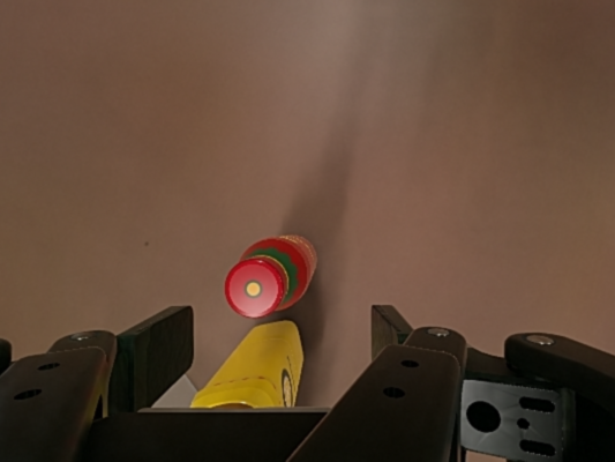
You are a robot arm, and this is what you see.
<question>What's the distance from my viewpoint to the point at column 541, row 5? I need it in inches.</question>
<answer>Around 14.2 inches.</answer>
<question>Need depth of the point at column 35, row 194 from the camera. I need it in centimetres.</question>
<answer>Maybe 40.7 centimetres.</answer>
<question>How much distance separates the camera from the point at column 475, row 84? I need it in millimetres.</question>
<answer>367 millimetres.</answer>
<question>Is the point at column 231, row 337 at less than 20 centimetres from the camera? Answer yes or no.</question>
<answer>No.</answer>
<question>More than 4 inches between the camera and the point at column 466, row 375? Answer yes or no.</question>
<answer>No.</answer>
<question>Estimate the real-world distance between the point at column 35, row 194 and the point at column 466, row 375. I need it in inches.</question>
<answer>It's about 19.9 inches.</answer>
